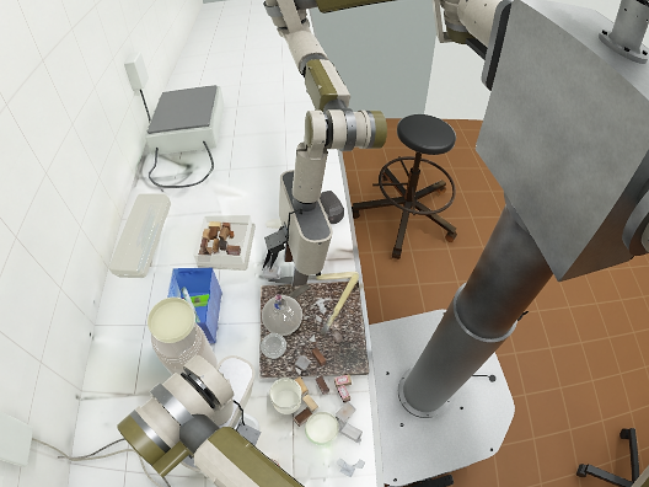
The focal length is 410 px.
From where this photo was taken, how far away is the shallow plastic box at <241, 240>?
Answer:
0.939m.
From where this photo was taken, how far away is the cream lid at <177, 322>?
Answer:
0.645m.
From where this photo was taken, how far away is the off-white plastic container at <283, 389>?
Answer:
0.719m.
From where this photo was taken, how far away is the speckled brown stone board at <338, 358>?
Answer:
0.756m.
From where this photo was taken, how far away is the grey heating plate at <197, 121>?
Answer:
1.107m.
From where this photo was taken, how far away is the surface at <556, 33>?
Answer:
0.386m.
